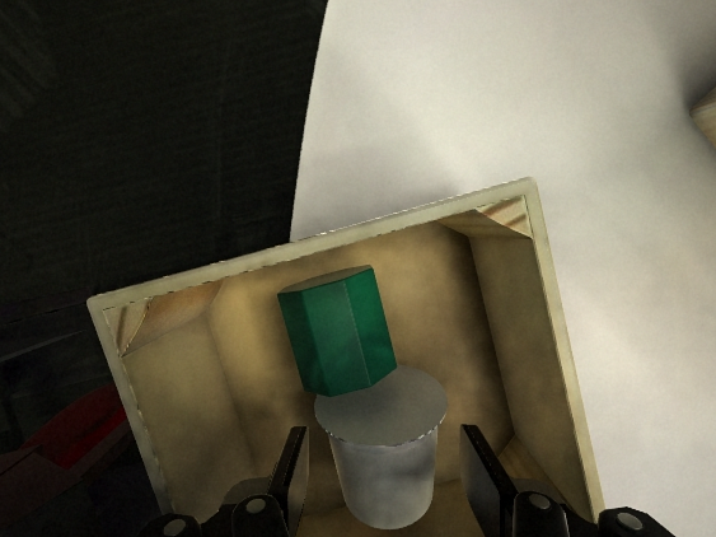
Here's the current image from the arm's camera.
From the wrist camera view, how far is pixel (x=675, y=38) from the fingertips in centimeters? ~20.8 centimetres.
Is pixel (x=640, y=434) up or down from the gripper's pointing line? Down.
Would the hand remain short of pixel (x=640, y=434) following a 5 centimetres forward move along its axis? Nope.
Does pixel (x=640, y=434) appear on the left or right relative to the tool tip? Right.
